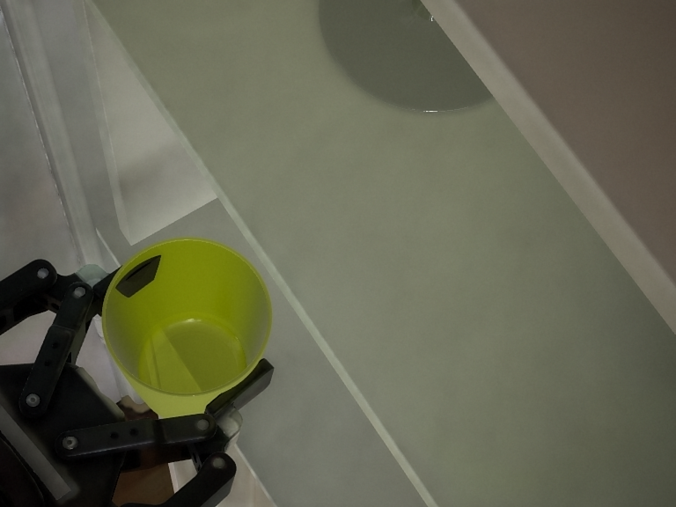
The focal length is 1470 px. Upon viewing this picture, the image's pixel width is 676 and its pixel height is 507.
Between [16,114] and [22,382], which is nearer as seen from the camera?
[22,382]

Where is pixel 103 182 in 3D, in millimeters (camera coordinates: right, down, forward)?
(-175, -53, 1102)

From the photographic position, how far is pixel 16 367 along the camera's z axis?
2.126 feet

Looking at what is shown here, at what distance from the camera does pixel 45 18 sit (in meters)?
0.874

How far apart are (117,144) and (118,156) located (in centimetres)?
1.1

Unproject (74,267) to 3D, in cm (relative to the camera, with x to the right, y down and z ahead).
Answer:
(-22.0, 1.1, 122.9)

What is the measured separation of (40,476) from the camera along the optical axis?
24.55 inches

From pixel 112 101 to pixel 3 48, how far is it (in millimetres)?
292

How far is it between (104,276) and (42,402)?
0.072 metres

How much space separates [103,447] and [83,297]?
7.4 centimetres

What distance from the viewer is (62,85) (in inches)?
37.40

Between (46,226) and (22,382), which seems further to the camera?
(46,226)

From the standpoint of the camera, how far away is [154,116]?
26.28 inches

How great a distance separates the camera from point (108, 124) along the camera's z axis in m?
0.648

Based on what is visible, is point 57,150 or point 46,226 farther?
point 46,226

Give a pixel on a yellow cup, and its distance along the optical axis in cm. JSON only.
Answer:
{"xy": [194, 287], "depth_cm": 71.5}

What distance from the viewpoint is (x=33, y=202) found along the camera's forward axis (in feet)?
3.567

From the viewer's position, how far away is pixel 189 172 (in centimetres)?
74.2
